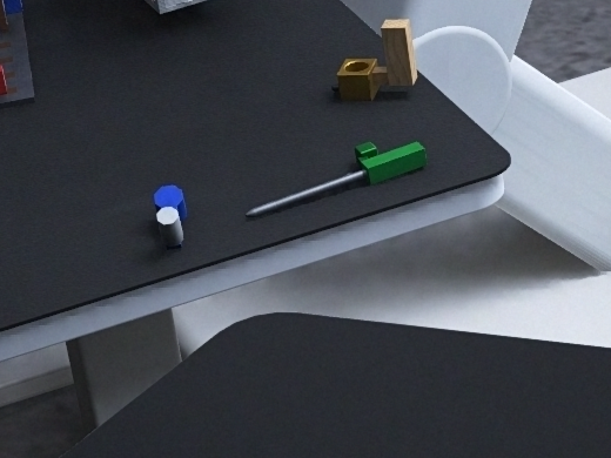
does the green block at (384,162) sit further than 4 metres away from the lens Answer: no
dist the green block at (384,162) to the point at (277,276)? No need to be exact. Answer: That's roughly 0.8 metres.
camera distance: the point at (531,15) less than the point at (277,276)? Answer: no
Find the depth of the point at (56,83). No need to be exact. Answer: It's roughly 2.2 metres from the lens.
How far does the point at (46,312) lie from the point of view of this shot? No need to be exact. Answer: 1.9 metres.
